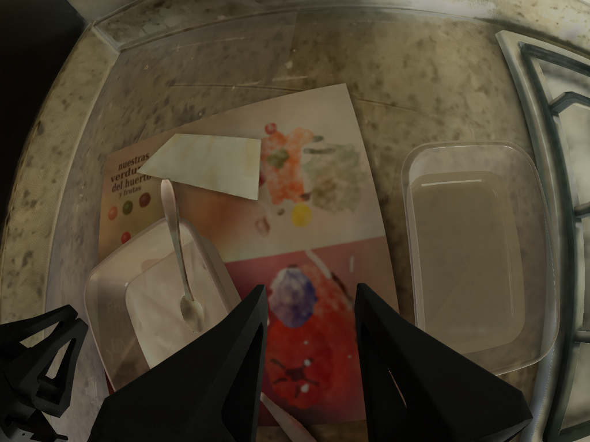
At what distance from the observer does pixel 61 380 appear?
142mm

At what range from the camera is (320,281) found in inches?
8.24

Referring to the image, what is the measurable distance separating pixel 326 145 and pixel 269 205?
7.0 cm

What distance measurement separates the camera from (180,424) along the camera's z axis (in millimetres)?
35

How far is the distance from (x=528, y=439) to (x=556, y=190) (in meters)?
0.221

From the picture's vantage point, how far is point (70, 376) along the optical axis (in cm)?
14.7

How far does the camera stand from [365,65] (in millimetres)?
251

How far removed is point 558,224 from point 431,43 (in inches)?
8.90

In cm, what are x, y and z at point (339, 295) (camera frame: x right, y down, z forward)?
(3.3, 5.5, 20.4)

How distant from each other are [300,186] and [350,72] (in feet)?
0.433

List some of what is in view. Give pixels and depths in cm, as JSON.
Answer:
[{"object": "black-handled knife", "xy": [297, 433], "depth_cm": 18.0}, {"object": "hob pan grate", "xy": [575, 339], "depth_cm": 13.3}, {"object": "metal spoon", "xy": [167, 190], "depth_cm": 17.7}, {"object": "flat pale slab", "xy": [199, 166], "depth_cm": 25.4}]

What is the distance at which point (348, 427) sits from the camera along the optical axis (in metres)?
0.178

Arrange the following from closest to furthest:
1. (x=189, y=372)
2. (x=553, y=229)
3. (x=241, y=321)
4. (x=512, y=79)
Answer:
(x=189, y=372), (x=241, y=321), (x=553, y=229), (x=512, y=79)

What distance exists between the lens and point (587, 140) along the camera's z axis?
0.181 metres

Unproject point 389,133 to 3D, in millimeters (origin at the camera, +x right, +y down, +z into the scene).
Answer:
(82, -76, 229)

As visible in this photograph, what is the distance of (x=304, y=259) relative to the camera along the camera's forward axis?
21.6cm

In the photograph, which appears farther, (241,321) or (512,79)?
(512,79)

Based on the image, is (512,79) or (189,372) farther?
(512,79)
